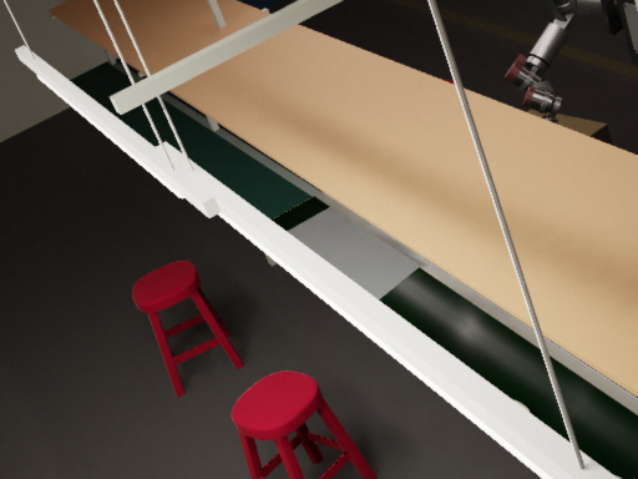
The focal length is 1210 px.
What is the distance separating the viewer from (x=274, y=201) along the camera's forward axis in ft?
15.401

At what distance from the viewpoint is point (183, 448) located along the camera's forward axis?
4.846 meters

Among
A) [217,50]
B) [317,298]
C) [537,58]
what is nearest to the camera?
[217,50]

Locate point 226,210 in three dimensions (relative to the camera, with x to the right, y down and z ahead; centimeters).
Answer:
(-16.0, -5.1, 209.4)

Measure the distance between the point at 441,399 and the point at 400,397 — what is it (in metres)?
0.179

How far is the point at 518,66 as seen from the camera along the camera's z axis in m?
3.978

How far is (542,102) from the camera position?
374.4 cm

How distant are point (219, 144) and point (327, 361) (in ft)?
3.632

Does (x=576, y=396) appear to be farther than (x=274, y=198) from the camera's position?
No

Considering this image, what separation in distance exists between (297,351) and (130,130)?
270.7 centimetres

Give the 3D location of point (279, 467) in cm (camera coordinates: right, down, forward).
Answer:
(-14.7, 85.0, 452.8)

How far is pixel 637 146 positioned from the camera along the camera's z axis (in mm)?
5640

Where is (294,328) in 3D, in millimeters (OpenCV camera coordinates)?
(-107, 392, 5326)

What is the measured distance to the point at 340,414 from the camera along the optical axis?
467.3 centimetres

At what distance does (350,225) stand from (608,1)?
117.6cm

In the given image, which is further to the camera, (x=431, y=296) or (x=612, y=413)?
(x=431, y=296)

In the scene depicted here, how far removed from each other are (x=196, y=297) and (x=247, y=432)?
44.90 inches

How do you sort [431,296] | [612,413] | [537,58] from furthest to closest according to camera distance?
[537,58] > [431,296] > [612,413]

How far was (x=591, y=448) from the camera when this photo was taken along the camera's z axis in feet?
9.575

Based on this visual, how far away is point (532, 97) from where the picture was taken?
12.295 ft

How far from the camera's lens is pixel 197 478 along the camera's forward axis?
15.243 feet

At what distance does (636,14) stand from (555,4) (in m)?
0.348

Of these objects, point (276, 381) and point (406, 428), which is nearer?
point (276, 381)
